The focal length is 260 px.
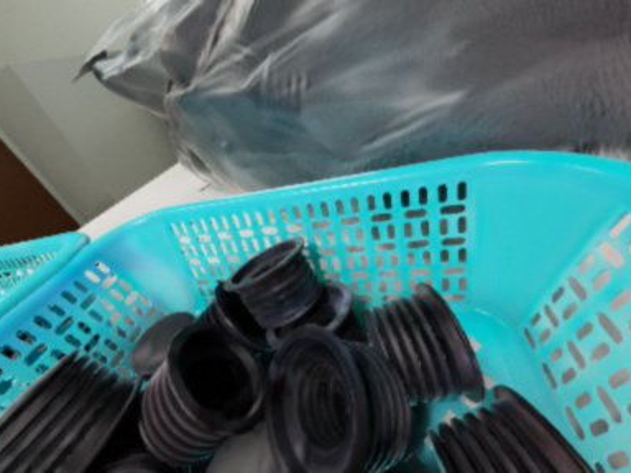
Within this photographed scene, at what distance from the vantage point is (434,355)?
0.078 metres

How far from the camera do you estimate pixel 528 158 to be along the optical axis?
89 millimetres

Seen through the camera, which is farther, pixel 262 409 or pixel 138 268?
pixel 138 268

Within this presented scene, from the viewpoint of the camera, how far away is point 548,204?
0.089 metres

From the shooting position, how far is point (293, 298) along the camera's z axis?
0.095 metres

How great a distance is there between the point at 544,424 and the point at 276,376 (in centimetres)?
6.2

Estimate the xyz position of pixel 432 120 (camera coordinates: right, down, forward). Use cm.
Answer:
(4.3, -4.4, 10.2)

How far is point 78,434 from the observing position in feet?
0.201

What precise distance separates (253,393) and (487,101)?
0.427 feet

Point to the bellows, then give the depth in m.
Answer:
[437, 352], 0.076 m

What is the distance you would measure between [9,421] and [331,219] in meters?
0.111

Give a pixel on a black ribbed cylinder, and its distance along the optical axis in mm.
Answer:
(355,411), 55 mm

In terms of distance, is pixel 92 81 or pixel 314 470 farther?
pixel 92 81

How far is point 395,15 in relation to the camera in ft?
0.318

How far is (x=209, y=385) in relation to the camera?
0.311 ft

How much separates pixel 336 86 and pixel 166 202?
1.084 ft

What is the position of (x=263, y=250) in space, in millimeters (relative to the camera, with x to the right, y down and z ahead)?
(-27, 7, 124)

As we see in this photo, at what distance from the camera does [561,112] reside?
0.096m

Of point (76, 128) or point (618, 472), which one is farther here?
point (76, 128)
